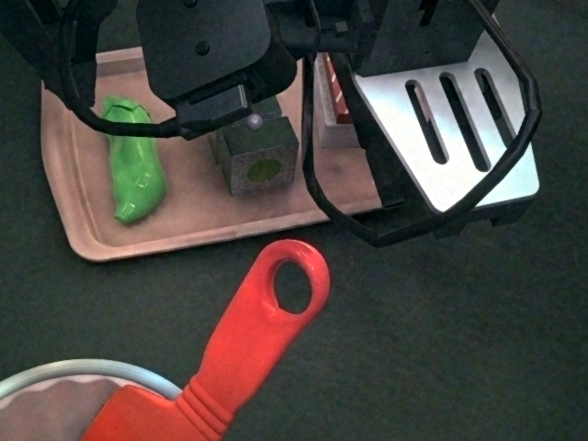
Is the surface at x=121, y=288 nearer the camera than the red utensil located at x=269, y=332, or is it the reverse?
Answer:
The red utensil located at x=269, y=332.
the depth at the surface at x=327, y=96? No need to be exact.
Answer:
About 47 cm.
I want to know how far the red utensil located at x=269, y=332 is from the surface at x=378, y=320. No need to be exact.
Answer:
About 19 cm.
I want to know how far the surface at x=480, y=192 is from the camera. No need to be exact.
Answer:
About 23 cm.
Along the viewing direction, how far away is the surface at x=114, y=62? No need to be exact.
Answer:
About 49 cm.
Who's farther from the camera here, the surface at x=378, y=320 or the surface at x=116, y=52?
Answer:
The surface at x=116, y=52.
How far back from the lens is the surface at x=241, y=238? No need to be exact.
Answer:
About 44 cm.
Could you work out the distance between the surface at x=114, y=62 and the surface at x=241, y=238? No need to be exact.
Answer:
About 14 cm.
